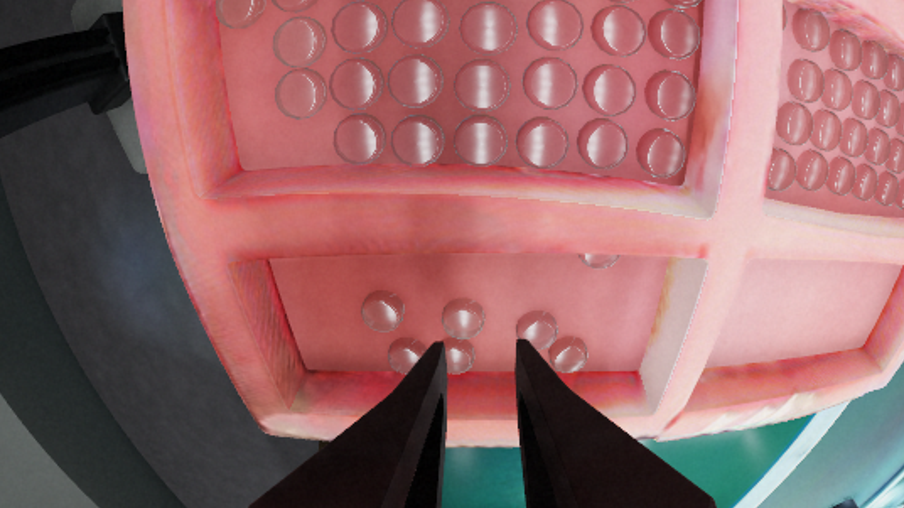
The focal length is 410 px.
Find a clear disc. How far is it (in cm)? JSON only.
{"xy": [466, 319], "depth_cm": 13.2}
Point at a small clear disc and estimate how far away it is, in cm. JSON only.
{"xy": [382, 319], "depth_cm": 13.2}
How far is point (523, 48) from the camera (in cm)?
8.8
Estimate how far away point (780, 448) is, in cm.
21.1
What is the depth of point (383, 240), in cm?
9.6
